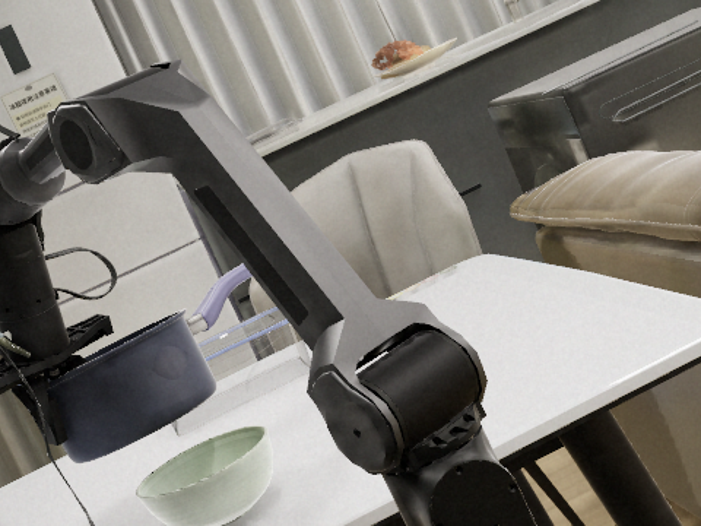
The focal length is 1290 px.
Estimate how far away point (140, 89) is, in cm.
88.3
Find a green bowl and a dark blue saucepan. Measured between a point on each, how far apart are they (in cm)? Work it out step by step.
Green bowl: pixel (186, 490), depth: about 110.2 cm
Dark blue saucepan: pixel (124, 389), depth: about 115.9 cm
Gap across the image: about 10.0 cm
Depth gap = 115.9 - 110.2 = 5.7 cm
Total distance = sqrt(gap across the image^2 + depth gap^2) = sqrt(10.0^2 + 5.7^2) = 11.5 cm
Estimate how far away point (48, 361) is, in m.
1.142
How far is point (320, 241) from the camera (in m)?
0.839
